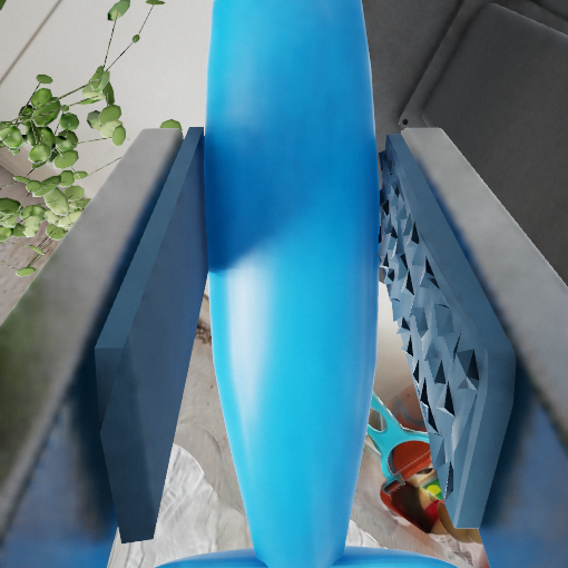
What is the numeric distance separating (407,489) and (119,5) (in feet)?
3.75

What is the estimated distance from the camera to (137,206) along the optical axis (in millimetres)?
66

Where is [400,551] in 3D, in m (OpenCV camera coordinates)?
(0.023, 0.054, 0.129)

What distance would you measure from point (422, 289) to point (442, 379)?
0.039 feet

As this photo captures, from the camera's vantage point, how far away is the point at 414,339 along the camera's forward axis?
0.07 metres

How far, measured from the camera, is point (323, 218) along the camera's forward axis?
8.5 centimetres

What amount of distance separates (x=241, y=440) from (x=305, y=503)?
0.02 m

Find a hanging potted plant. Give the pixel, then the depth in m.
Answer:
(60, 218), 0.290 m

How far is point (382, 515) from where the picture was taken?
117.9cm

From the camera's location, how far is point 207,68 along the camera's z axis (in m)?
0.08

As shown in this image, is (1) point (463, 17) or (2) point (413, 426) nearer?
(1) point (463, 17)

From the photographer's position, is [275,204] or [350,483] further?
[350,483]

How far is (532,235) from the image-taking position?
0.41 meters

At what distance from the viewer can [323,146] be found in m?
0.08

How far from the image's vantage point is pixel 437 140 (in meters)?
0.09

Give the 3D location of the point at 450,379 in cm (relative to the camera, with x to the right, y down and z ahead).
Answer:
(1.4, 0.8, 5.4)

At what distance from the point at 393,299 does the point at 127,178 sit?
0.04 metres

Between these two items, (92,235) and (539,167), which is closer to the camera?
(92,235)
